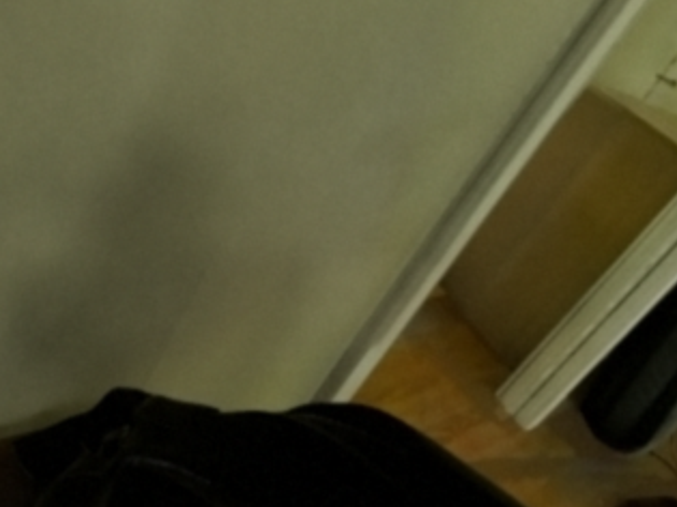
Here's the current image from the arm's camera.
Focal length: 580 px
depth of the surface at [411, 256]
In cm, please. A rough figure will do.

Approx. 74 cm.

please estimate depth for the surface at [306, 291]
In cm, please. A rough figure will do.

Approx. 64 cm.

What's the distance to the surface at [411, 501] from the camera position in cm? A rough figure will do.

Approx. 14 cm.

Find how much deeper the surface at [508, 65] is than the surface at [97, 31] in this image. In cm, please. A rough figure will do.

Approx. 25 cm.

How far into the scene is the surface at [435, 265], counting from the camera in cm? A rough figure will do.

Approx. 75 cm.

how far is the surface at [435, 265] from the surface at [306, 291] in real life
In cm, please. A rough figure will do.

Approx. 19 cm.

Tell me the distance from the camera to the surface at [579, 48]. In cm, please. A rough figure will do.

Approx. 56 cm.

